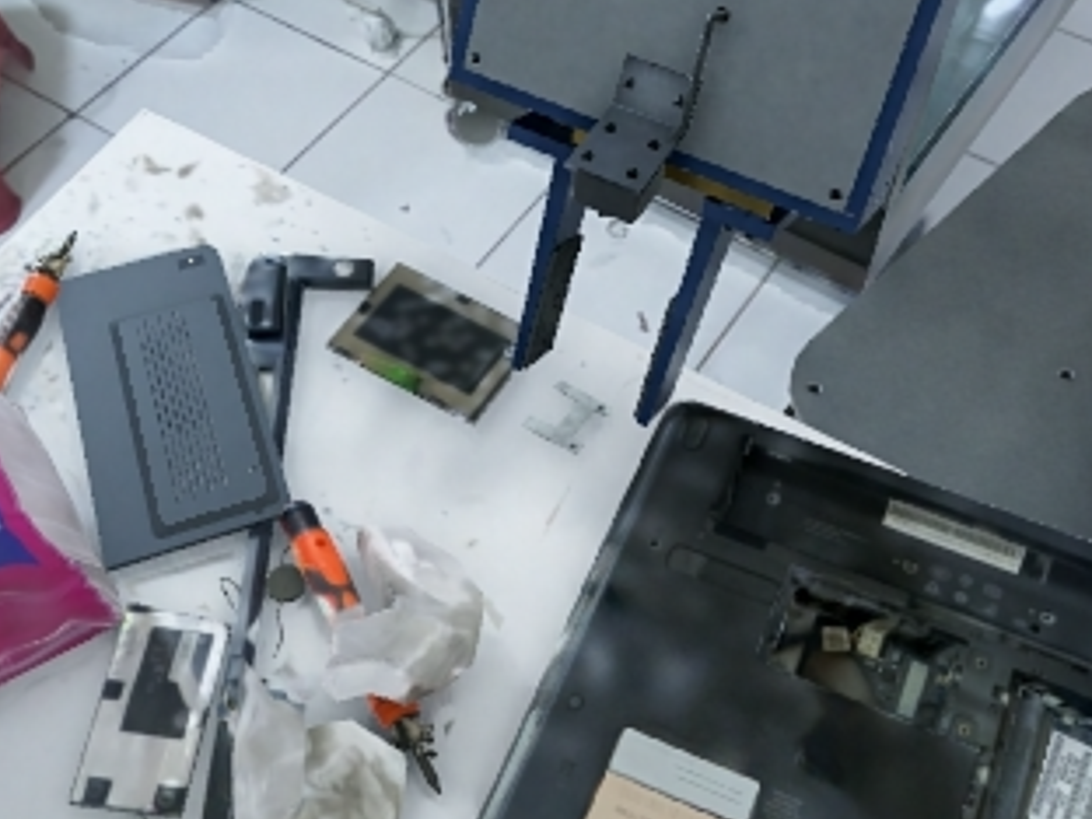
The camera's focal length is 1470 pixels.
- Any idea how wide the dark grey vented cover seen at 190,456 is?
- Roughly 7.7cm.
- Of the crumpled tissue seen at 446,610 and the orange black screwdriver seen at 22,334, which one is farther from the camera?
- My answer is the orange black screwdriver.
